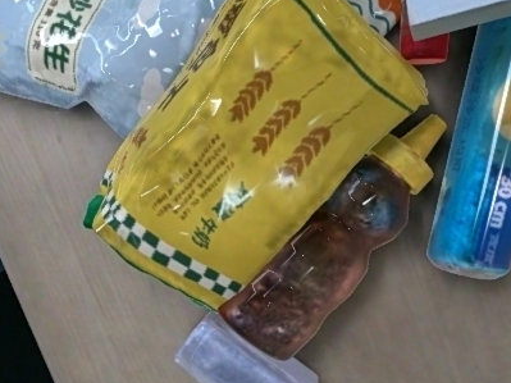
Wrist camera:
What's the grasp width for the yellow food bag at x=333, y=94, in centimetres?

9.7 centimetres

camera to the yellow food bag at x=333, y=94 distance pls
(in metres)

0.263 metres

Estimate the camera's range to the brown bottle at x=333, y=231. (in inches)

11.8 inches

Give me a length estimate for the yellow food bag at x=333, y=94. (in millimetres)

158 millimetres

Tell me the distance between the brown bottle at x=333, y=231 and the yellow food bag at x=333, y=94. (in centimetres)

7.3 centimetres

